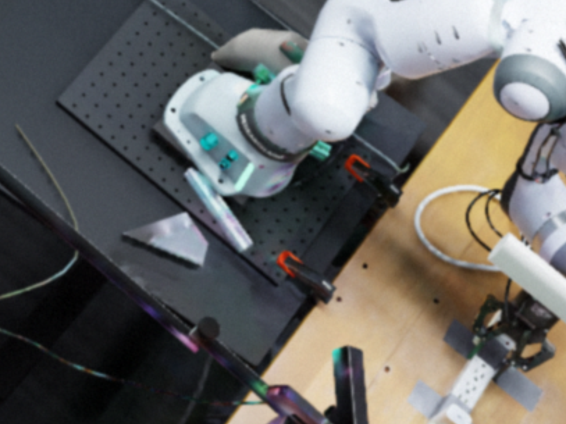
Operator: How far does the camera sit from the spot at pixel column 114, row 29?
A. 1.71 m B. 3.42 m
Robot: B. 3.42 m
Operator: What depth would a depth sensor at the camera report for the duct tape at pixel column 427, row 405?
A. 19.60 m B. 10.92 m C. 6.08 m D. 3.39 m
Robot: D. 3.39 m
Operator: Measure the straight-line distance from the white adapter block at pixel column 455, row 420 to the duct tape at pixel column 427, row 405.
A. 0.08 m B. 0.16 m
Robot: A. 0.08 m
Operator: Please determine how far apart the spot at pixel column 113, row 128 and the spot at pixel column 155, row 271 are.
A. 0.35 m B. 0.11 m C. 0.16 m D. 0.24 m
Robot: D. 0.24 m
